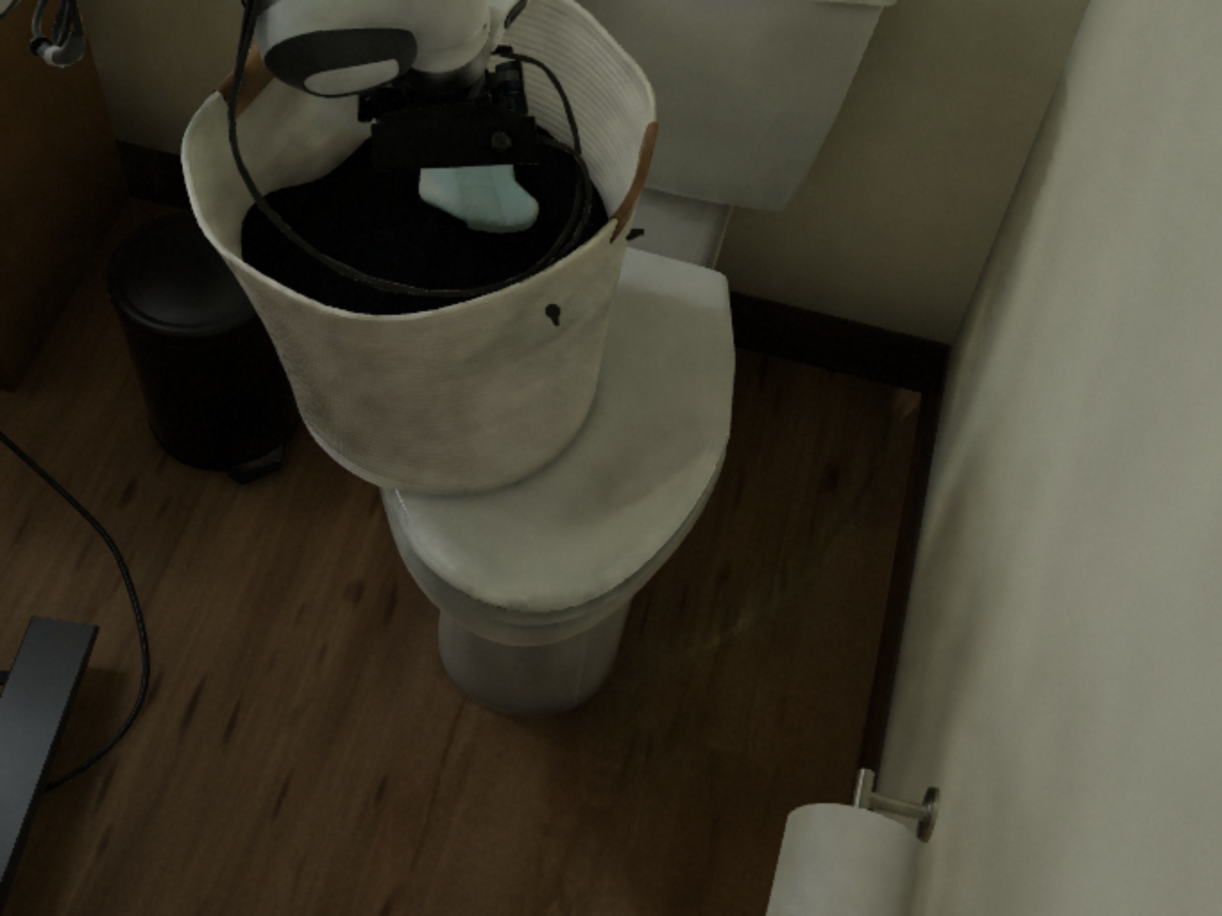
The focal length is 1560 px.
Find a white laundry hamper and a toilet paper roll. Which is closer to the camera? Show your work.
White laundry hamper: at (471, 419), depth ≈ 146.3 cm
Toilet paper roll: at (847, 873), depth ≈ 131.0 cm
Compare the depths: 131.0 < 146.3
Answer: toilet paper roll
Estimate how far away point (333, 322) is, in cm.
128.2
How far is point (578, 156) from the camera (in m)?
1.29
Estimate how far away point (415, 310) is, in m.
1.46
